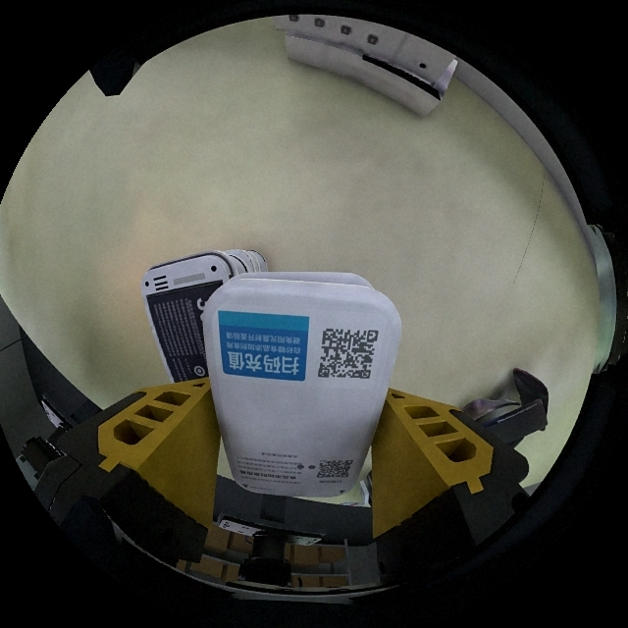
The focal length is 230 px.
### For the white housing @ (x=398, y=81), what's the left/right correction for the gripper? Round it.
Maybe 7 cm to the right.

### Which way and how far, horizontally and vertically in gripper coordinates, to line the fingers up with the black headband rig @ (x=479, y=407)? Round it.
It's 19 cm to the right and 11 cm down in the gripper's frame.

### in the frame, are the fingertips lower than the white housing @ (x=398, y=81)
Yes.

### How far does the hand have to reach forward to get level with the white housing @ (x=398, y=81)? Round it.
10 cm from the fingertips.

